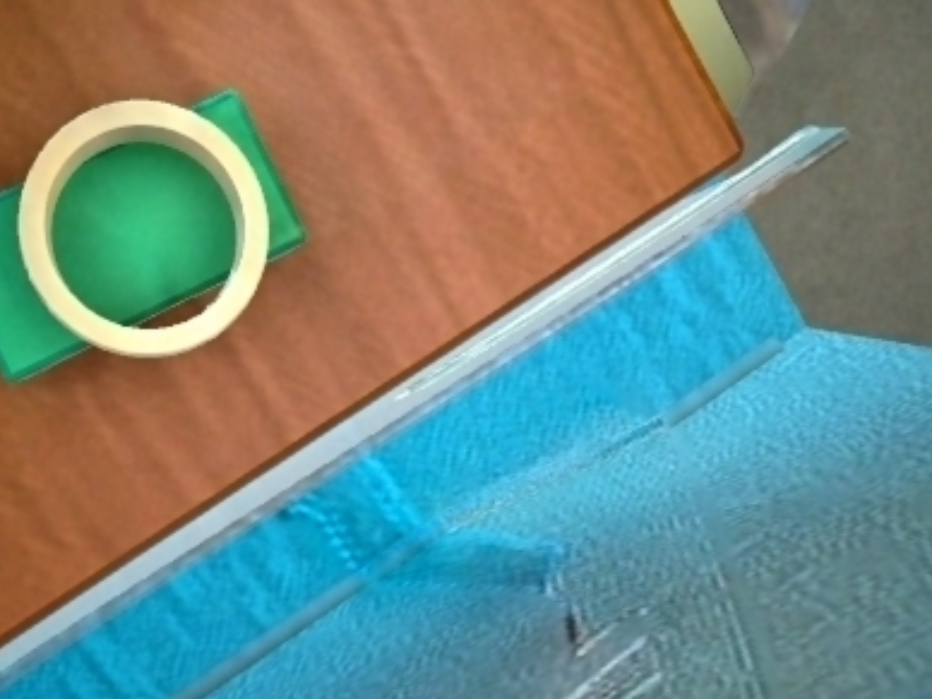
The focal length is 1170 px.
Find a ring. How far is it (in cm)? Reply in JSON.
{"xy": [111, 335], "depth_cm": 19.2}
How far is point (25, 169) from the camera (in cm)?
23.3
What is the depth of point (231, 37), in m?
0.241
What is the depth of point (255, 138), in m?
0.212
